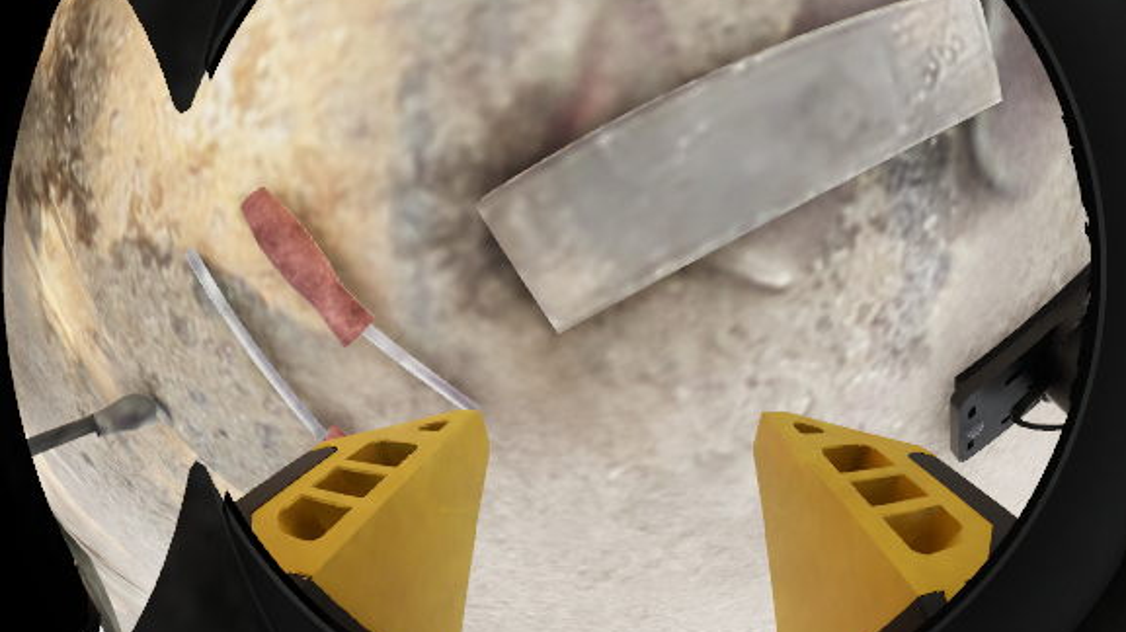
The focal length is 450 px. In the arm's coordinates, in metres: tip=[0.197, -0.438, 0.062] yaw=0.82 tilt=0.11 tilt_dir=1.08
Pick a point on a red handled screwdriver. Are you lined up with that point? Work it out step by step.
Red handled screwdriver: at (215, 299)
Where the gripper would land: (602, 296)
Gap right in the image ≈ -0.163 m
Gap up in the image ≈ 0.015 m
Image right, in the arm's axes = (cos(yaw), sin(yaw)) = (cos(0.82), sin(0.82)) = (0.682, 0.731)
Image up, in the arm's axes = (-sin(yaw), cos(yaw)) = (-0.731, 0.682)
Move = gap right × image right + gap up × image up = -0.163 × (0.682, 0.731) + 0.015 × (-0.731, 0.682) = (-0.122, -0.109) m
Goal = tip + move = (0.197, -0.438) + (-0.122, -0.109) = (0.075, -0.547) m
Length of the move = √((-0.122)² + (-0.109)²) = 0.164 m
Lined up (within 0.02 m)? 0.164 ≥ 0.02, so no
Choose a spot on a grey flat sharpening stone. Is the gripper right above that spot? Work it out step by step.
Grey flat sharpening stone: at (717, 127)
Where the gripper would land: (602, 296)
Gap right in the image ≈ 0.034 m
Gap up in the image ≈ 0.060 m
Image right, in the arm's axes = (cos(yaw), sin(yaw)) = (cos(0.82), sin(0.82)) = (0.682, 0.731)
Image up, in the arm's axes = (-sin(yaw), cos(yaw)) = (-0.731, 0.682)
Move = gap right × image right + gap up × image up = 0.034 × (0.682, 0.731) + 0.060 × (-0.731, 0.682) = (-0.021, 0.066) m
Goal = tip + move = (0.197, -0.438) + (-0.021, 0.066) = (0.176, -0.372) m
Length of the move = √((-0.021)² + 0.066²) = 0.069 m
Lined up (within 0.02 m)? 0.069 ≥ 0.02, so no
